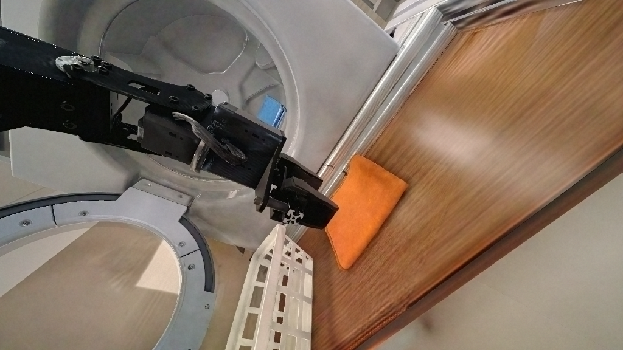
[request] What's the 3D distance the orange cloth seen at (362, 181) to the white plastic basket seen at (302, 285)?
[reply] 5.4 inches
[request] Given the spot at (130, 68) and the spot at (469, 82), return the one closer to the camera.
[reply] the spot at (469, 82)
[request] Tell me how far into the scene the spot at (349, 233) sits, measured from the camera.
[reply] 7.7 inches
[request] Where along the depth axis is the orange cloth seen at (362, 181), counting from the camera?
[reply] 8.8 inches
[request] Q: distance between the spot at (454, 150) and the spot at (349, 233)?
[reply] 4.6 inches
[request] From the viewpoint of this shot, is the white plastic basket seen at (302, 285) under 18 inches away?
[reply] yep
